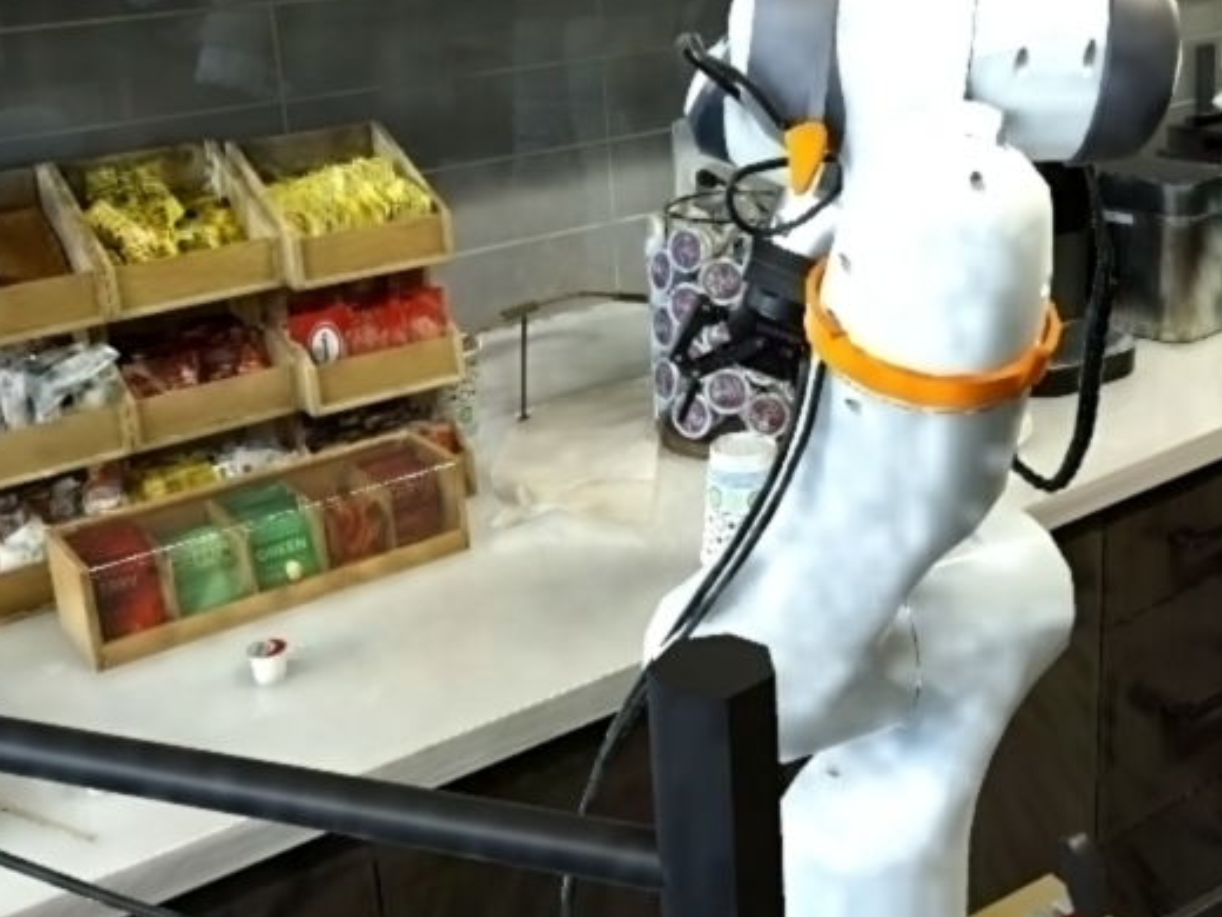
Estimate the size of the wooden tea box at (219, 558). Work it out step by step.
Physical size ≈ 37.2 cm
Endpoints: (56, 605), (465, 489)
Size in the image = sqrt((465 - 56)^2 + (605 - 489)^2) = 425 px
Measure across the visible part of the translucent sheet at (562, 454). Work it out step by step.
Physical size ≈ 18.3 cm
Endpoints: (498, 454), (657, 456)
Size in the image = sqrt((657 - 498)^2 + (456 - 454)^2) = 159 px
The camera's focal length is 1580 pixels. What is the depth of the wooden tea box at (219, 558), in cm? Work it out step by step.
Distance = focal length * physical size / size in the image = 1580 * 37.2 / 425 = 138.3 cm
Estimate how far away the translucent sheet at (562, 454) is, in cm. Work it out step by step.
Distance = focal length * physical size / size in the image = 1580 * 18.3 / 159 = 181.8 cm
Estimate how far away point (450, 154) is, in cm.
180.3
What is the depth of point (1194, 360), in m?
1.992
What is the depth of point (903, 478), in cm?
74.7
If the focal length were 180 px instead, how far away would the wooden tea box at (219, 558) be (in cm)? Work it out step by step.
Distance = focal length * physical size / size in the image = 180 * 37.2 / 425 = 15.8 cm
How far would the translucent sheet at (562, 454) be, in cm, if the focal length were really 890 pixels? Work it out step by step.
Distance = focal length * physical size / size in the image = 890 * 18.3 / 159 = 102.4 cm
